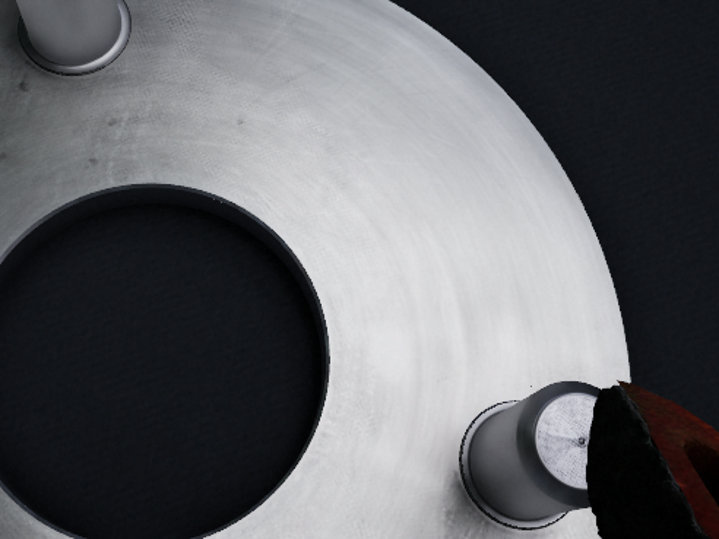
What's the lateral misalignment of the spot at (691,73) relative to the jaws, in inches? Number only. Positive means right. 2.8
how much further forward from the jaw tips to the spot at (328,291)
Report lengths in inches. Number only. 2.0
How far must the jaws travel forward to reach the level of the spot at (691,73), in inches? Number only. 3.4
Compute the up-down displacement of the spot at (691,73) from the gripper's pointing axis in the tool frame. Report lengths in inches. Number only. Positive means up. 0.3
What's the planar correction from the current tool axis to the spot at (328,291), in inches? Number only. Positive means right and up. 0.3, -0.5
